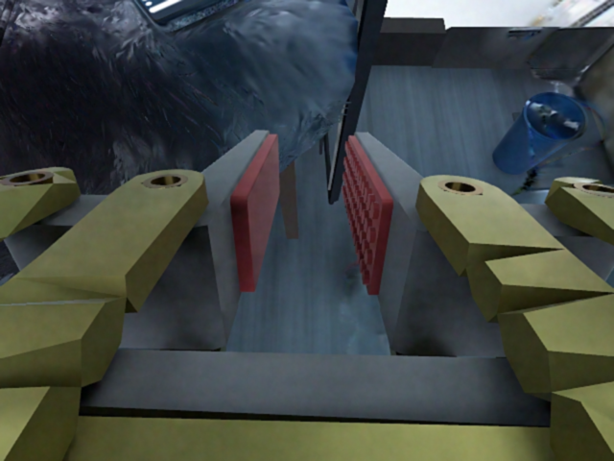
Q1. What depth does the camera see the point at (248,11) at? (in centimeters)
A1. 22.8 centimeters.

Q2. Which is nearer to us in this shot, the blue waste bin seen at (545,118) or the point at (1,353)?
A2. The point at (1,353).

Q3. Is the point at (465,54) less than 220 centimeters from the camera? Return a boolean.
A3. True

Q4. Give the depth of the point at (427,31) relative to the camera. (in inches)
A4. 39.5 inches.

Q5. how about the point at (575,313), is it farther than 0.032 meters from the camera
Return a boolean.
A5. False

